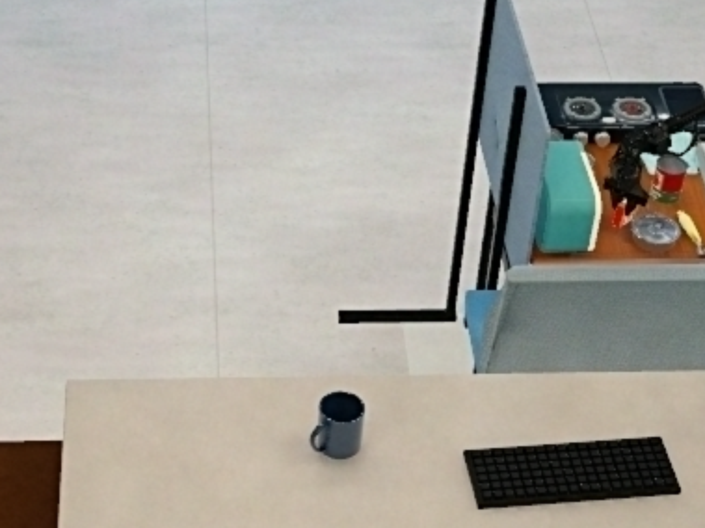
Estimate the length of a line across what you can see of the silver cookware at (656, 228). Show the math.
Real size ~ 9.8 cm
Endpoints: (632, 224), (680, 233)
Apparent size = sqrt((680 - 632)**2 + (233 - 224)**2) = 49 px
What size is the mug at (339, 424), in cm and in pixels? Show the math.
Real size ~ 11.9 cm
Endpoints: (331, 459), (348, 392)
Apparent size = sqrt((348 - 331)**2 + (459 - 392)**2) = 69 px
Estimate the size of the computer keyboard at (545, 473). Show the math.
Real size ~ 35.5 cm
Endpoints: (470, 479), (671, 464)
Apparent size = sqrt((671 - 470)**2 + (479 - 464)**2) = 202 px
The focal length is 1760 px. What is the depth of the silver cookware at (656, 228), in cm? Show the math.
Depth = focal length * real size / apparent size = 1760 * 9.8 / 49 = 352.0 cm
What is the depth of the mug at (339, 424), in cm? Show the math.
Depth = focal length * real size / apparent size = 1760 * 11.9 / 69 = 303.5 cm
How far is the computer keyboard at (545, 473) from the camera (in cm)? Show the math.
Depth = focal length * real size / apparent size = 1760 * 35.5 / 202 = 309.3 cm
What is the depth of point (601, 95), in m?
3.911
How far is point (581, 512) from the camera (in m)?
3.003
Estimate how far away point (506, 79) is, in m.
3.700
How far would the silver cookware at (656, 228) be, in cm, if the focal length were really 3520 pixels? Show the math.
Depth = focal length * real size / apparent size = 3520 * 9.8 / 49 = 704.0 cm
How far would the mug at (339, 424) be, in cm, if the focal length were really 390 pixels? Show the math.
Depth = focal length * real size / apparent size = 390 * 11.9 / 69 = 67.3 cm
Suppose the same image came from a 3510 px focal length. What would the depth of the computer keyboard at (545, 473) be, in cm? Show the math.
Depth = focal length * real size / apparent size = 3510 * 35.5 / 202 = 616.9 cm
